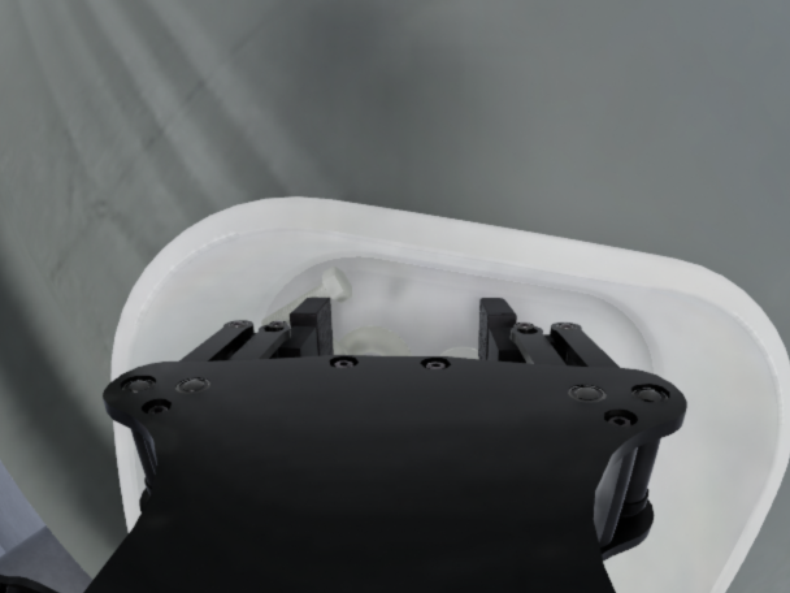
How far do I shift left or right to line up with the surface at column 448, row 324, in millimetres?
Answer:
14 millimetres to the right
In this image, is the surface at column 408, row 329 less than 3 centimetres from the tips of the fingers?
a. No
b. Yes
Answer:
b.
